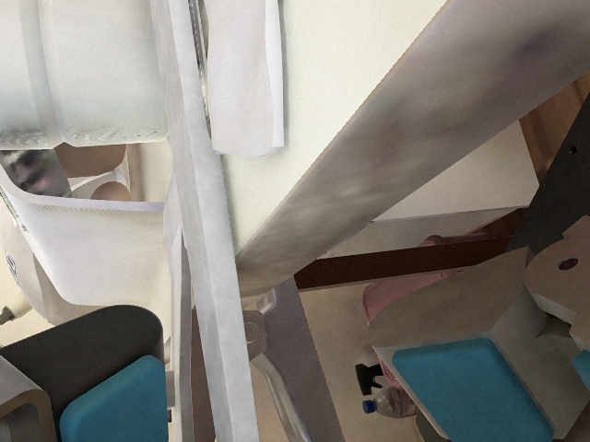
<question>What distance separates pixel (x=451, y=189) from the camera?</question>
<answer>103.0 cm</answer>
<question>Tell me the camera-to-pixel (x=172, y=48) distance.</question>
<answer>10.5 cm</answer>
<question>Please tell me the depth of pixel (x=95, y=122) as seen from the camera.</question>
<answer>14.6 cm</answer>
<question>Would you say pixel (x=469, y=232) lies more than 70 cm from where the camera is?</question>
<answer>yes</answer>
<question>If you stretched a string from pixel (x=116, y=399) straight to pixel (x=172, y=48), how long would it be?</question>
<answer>6.1 cm</answer>
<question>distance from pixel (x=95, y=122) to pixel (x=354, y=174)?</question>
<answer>10.3 cm</answer>
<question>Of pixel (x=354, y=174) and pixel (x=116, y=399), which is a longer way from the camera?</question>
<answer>pixel (x=116, y=399)</answer>
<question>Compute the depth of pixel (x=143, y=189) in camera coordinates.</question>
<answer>30.1 cm</answer>
